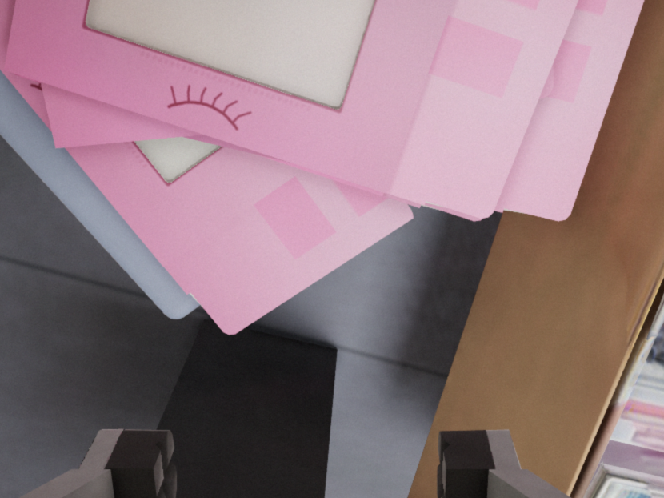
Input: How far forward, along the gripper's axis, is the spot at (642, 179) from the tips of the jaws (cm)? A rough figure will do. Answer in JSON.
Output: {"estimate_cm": 36}
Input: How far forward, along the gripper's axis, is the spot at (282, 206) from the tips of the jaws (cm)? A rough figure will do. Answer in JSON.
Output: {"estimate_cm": 40}
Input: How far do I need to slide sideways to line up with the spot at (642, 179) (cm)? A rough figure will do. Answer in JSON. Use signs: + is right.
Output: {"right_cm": 18}
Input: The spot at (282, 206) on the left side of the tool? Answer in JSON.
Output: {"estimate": true}
